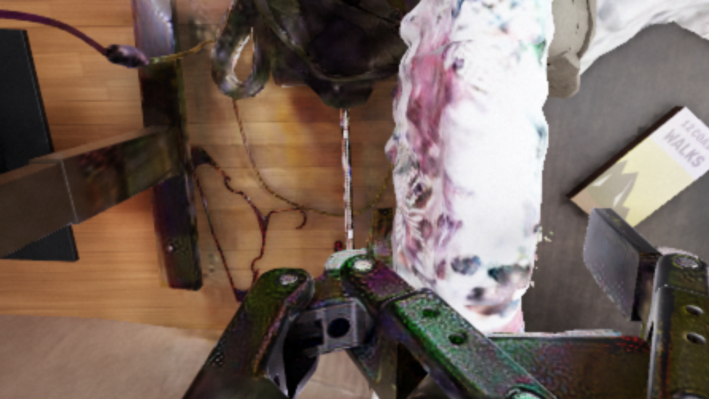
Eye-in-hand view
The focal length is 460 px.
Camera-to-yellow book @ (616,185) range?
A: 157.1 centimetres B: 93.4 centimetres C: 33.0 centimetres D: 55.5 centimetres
D
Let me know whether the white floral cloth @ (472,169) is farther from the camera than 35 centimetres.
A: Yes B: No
B
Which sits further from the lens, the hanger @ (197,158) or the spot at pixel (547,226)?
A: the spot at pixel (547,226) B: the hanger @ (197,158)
B
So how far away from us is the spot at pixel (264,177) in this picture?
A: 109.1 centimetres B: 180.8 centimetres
A
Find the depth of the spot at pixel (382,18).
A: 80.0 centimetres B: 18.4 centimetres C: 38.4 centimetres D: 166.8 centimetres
A
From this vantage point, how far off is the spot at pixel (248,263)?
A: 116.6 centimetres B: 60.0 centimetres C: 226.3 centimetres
A
